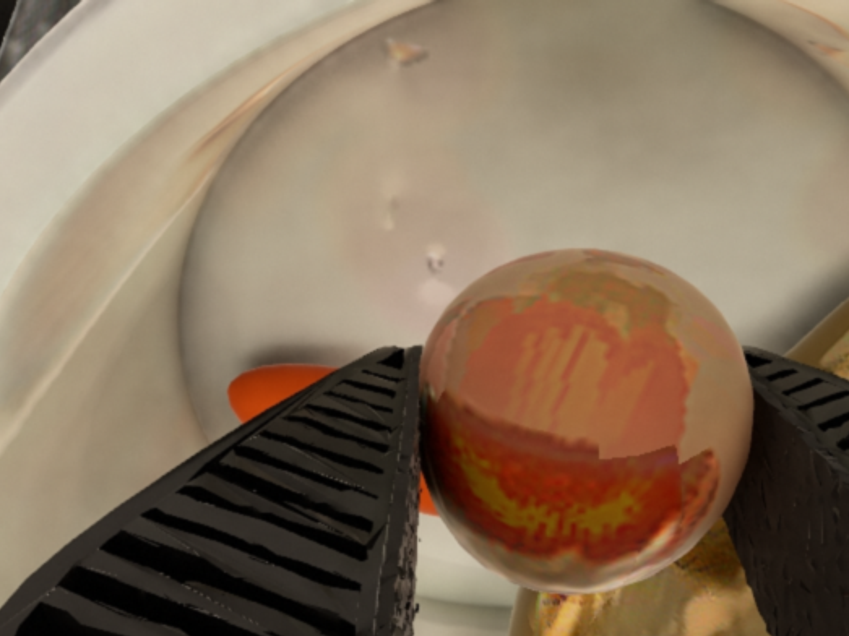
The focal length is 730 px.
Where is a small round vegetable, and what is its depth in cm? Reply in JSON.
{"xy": [538, 448], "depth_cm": 6.6}
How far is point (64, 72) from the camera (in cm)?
8.5
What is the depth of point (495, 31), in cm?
16.6
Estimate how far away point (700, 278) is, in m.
0.197
